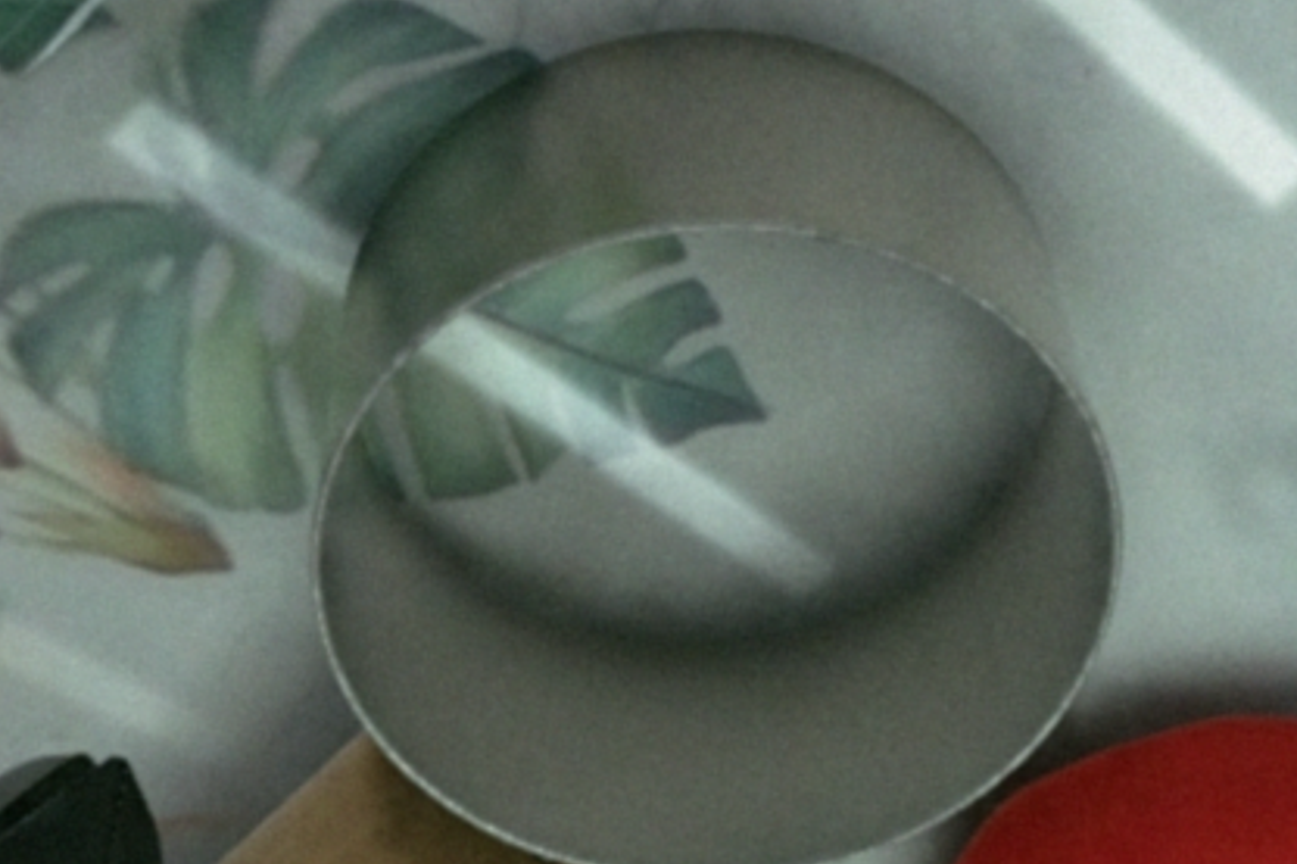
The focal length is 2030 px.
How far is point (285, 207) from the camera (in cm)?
18.7
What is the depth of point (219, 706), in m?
0.21
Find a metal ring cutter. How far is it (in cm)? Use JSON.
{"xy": [584, 135], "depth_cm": 16.6}
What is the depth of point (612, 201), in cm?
15.6
